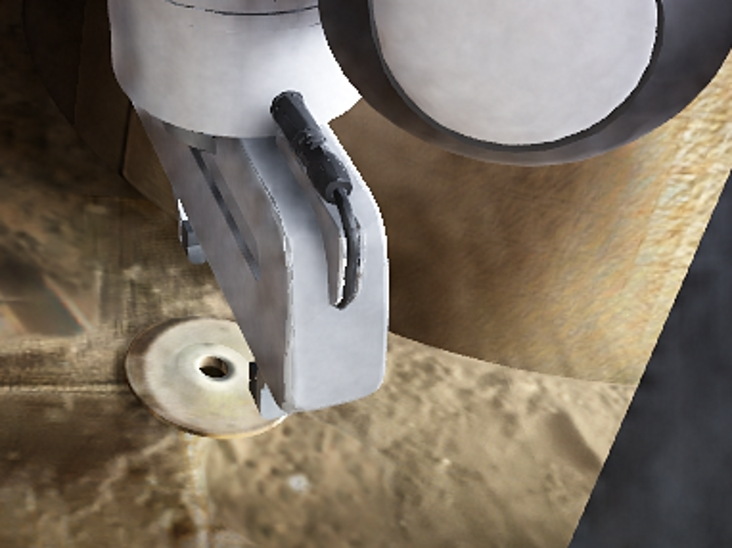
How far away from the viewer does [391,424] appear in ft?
1.951

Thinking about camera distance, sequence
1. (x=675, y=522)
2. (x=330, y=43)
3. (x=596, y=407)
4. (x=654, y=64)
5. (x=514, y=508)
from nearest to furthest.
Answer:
(x=654, y=64) < (x=330, y=43) < (x=675, y=522) < (x=514, y=508) < (x=596, y=407)

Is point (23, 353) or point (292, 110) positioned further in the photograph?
point (23, 353)

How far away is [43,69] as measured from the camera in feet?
2.415

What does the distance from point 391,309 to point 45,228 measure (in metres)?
0.158

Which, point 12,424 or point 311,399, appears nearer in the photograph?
point 311,399

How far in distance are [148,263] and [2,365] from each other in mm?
95

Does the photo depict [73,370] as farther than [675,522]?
Yes

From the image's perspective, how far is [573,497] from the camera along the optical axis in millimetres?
589

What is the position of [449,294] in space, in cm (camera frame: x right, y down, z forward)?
(3.6, 0.9, 62.4)

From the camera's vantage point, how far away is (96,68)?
0.678m

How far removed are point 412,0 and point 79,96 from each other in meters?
0.404

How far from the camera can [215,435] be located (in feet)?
1.835

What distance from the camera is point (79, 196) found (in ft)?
2.181

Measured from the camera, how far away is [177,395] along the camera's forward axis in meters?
0.570

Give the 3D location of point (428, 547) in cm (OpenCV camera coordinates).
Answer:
(2.4, 10.3, 54.7)

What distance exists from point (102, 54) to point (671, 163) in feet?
0.878

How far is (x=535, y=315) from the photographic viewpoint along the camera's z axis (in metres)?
0.627

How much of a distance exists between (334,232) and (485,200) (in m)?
0.183

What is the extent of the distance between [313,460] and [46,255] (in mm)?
155

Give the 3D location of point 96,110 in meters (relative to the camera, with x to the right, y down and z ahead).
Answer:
(-0.129, -0.079, 0.687)

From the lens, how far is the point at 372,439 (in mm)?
584

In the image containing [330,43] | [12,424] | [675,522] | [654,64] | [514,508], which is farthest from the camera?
[514,508]
